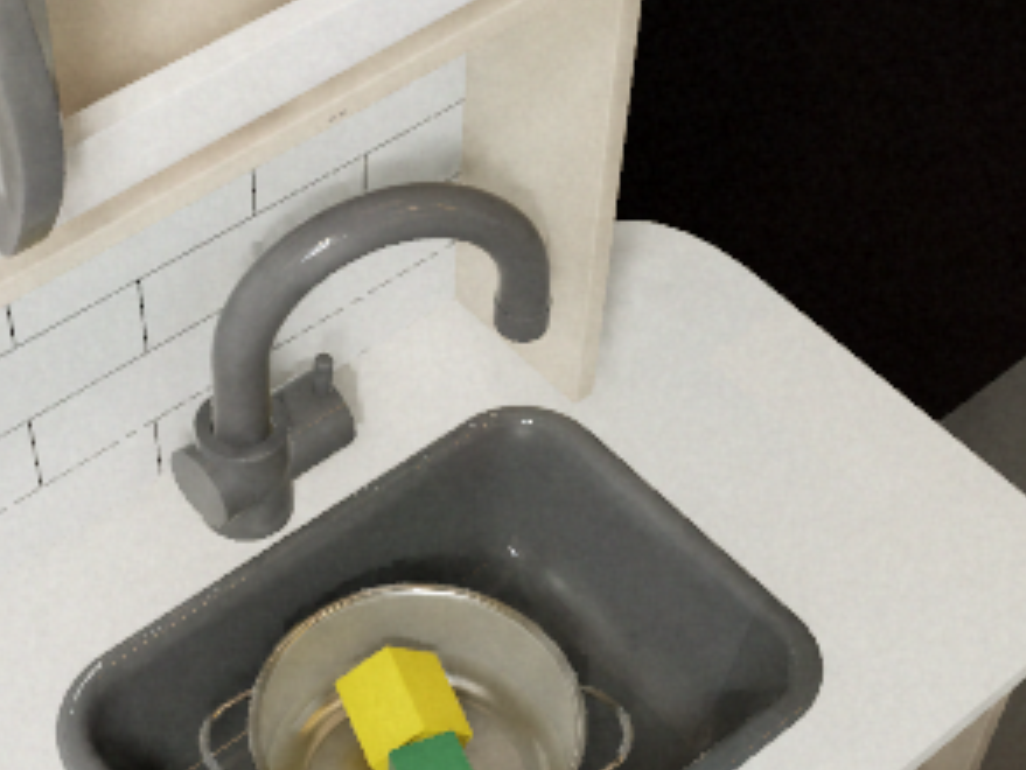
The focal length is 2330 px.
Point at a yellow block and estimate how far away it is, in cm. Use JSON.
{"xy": [414, 691], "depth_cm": 86.8}
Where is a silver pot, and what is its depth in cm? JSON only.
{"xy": [320, 754], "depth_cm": 89.2}
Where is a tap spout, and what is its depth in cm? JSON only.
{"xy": [414, 222], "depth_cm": 78.3}
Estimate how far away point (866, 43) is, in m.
1.870
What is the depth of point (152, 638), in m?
0.836
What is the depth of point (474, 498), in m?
0.926
